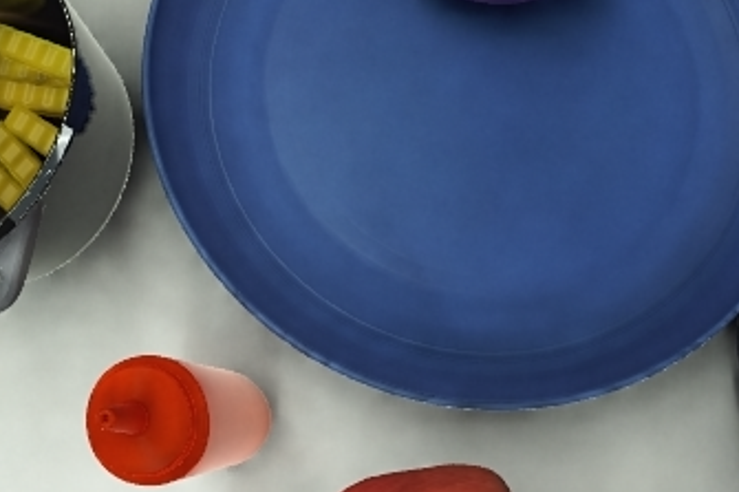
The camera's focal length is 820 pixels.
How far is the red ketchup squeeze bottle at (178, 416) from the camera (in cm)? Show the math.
Physical size ≈ 3.1 cm
Endpoints: (178, 360), (178, 480)
Size in pixels = 480 − 360 = 120 px
Depth = focal length × physical size ÷ size in pixels = 820 × 3.1 ÷ 120 = 21.2 cm
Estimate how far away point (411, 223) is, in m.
0.299
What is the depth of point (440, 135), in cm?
30.5
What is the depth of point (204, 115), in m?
0.297
